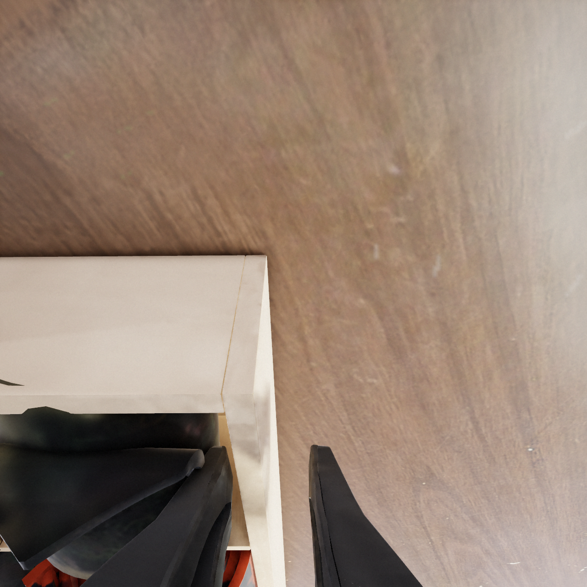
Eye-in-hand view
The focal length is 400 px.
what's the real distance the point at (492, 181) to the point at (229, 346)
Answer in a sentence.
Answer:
The real-world distance between the point at (492, 181) and the point at (229, 346) is approximately 3.3 inches.
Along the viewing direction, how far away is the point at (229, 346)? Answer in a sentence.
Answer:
By my estimate, the point at (229, 346) is 3.6 inches from the camera.
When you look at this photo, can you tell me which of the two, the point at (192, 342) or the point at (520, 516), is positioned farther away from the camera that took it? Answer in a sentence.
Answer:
Between the point at (520, 516) and the point at (192, 342), the one that lies farther from the camera is the point at (520, 516).
